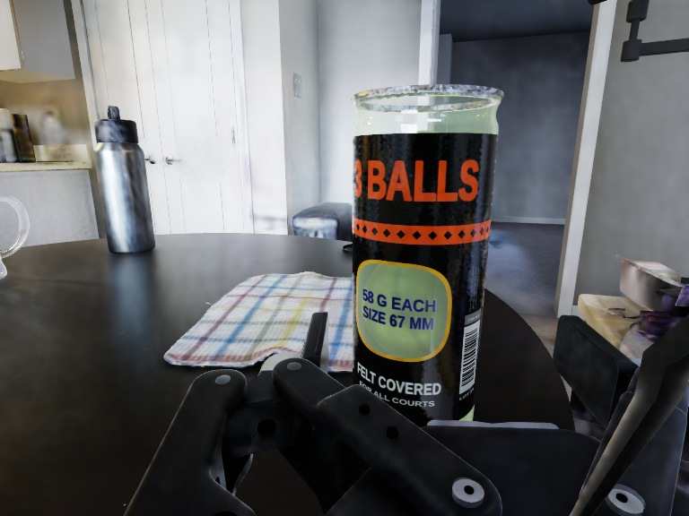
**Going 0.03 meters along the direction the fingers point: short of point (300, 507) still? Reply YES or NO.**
NO

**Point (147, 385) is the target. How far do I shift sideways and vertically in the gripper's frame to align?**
left by 0.210 meters and down by 0.122 meters

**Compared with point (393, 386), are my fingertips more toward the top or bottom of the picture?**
top

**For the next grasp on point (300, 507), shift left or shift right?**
left

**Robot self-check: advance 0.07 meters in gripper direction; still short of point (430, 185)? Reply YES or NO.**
NO

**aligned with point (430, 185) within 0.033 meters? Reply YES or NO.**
NO

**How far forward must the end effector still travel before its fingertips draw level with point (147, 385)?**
0.136 meters

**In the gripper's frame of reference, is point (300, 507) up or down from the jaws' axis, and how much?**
down by 0.119 meters

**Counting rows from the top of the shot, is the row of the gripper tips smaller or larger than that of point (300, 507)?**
smaller

